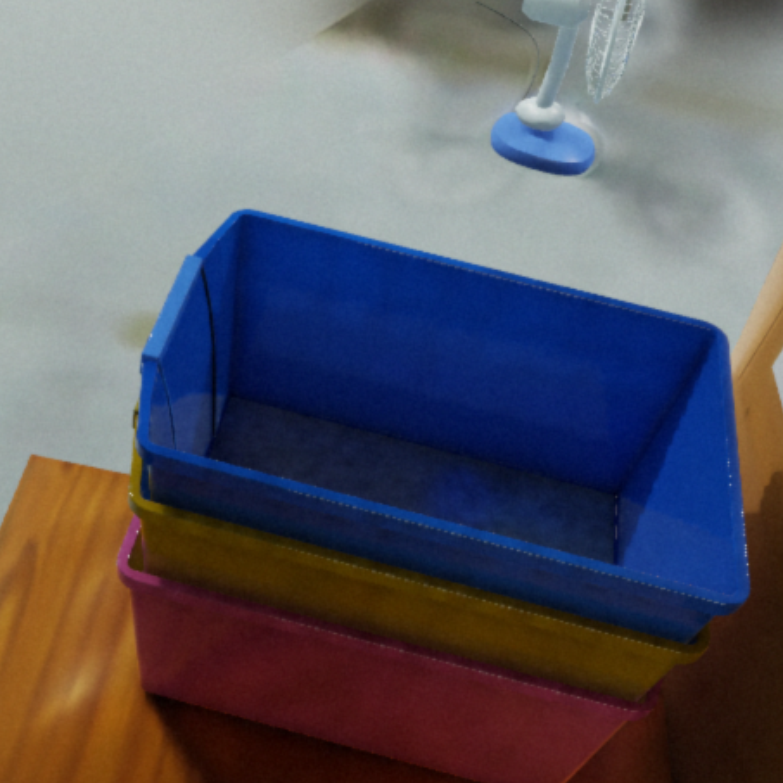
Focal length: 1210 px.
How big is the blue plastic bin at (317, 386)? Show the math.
Actual size: about 33.0 cm
Opposite edges: (148, 336), (741, 494)
Apparent size = sqrt((741 - 148)^2 + (494 - 336)^2) = 614 px
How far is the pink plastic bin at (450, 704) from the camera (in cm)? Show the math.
Actual size: about 29.1 cm
Opposite edges: (130, 599), (601, 745)
Apparent size = sqrt((601 - 130)^2 + (745 - 599)^2) = 493 px
Distance = focal length * actual size / apparent size = 1210 * 29.1 / 493 = 71.4 cm
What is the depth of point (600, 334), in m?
0.753
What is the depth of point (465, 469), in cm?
82.2
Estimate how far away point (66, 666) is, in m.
0.805
